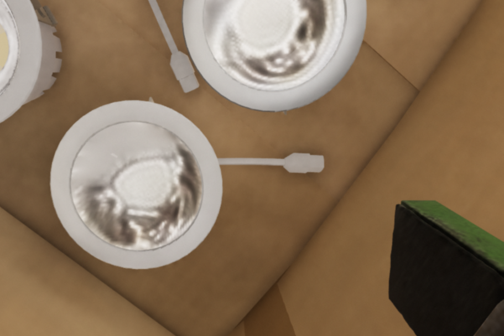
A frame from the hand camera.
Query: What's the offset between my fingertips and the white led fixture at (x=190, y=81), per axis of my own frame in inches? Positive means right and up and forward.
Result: (-0.3, +1.4, +4.3)
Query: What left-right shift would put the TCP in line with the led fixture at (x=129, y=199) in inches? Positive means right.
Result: -1.3
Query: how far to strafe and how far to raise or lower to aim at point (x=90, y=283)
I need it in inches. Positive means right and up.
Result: (-2.3, -2.5)
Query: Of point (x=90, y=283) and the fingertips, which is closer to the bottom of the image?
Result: point (x=90, y=283)
